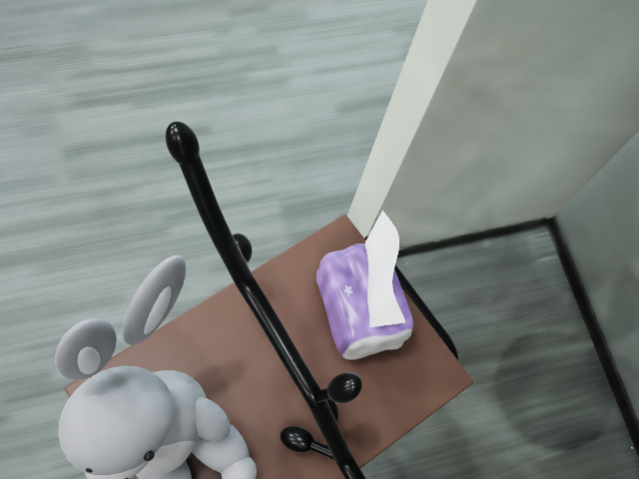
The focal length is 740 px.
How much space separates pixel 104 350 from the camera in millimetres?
674

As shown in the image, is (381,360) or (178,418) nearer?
(178,418)

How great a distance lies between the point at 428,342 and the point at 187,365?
322mm

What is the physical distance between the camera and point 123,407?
0.720 m

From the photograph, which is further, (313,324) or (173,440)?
(313,324)

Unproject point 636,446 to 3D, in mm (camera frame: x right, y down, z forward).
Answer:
(742, 485, 1734)

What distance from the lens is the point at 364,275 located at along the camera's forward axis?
0.936 metres

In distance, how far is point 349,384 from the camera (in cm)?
73.3

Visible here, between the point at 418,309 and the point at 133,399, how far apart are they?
43.6 centimetres

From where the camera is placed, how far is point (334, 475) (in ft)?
3.018

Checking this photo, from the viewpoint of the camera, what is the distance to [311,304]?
1001 millimetres

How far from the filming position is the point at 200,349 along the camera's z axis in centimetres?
96.1

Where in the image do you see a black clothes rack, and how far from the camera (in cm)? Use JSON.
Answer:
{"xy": [230, 247], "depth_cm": 77.5}

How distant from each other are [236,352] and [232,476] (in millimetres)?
165

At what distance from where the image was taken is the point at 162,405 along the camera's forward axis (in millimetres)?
747

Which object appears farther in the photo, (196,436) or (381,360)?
(381,360)

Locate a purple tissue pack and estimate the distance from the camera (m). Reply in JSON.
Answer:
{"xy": [360, 295], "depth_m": 0.927}

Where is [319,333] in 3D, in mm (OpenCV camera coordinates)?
(-1, 126, 987)

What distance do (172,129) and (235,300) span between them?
0.354 metres
